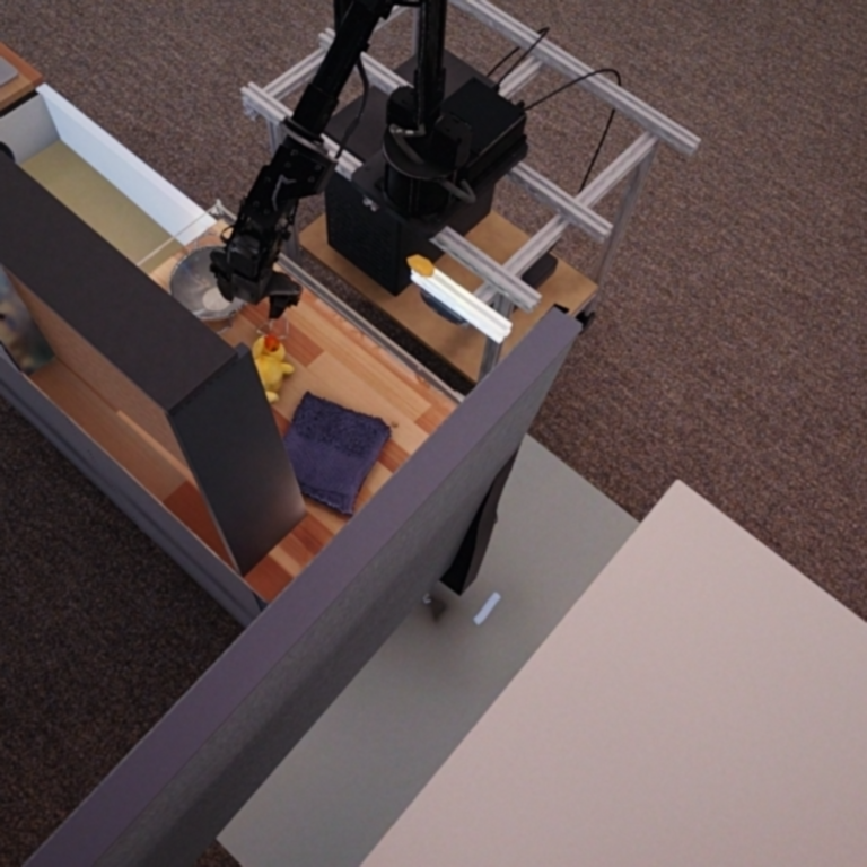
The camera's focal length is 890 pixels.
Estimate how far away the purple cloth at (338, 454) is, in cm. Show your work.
Real size: about 9.7 cm
Opposite edges: (287, 429), (370, 470)
Size in pixels = sqrt((370 - 287)^2 + (470 - 429)^2) = 93 px
Depth = focal length * real size / size in pixels = 890 * 9.7 / 93 = 92.8 cm
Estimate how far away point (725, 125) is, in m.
1.915
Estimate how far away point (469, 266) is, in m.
1.073
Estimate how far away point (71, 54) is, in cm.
188.2
